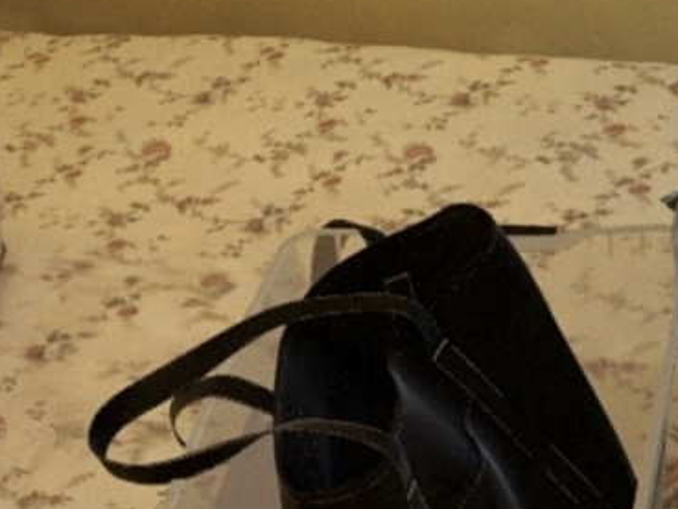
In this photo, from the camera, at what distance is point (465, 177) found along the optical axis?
2.772 meters

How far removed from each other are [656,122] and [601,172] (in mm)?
119

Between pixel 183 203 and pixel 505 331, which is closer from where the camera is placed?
pixel 505 331

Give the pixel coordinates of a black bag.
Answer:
[489,447]

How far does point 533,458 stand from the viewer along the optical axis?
6.855ft

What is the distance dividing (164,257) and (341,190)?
0.227m

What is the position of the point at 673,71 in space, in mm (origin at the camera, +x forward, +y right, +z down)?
(2906, 408, -224)

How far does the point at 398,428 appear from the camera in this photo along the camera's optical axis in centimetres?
189.2

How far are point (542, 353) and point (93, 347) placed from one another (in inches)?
24.94

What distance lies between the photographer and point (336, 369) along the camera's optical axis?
2.107m

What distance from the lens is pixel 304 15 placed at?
3392mm

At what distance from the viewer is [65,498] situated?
2.355 meters

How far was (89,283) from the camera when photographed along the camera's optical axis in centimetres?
268.0

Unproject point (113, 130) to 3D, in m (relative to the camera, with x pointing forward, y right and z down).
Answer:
(2.984, -0.284, -0.156)

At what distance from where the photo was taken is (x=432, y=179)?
9.119 ft

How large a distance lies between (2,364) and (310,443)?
663 mm
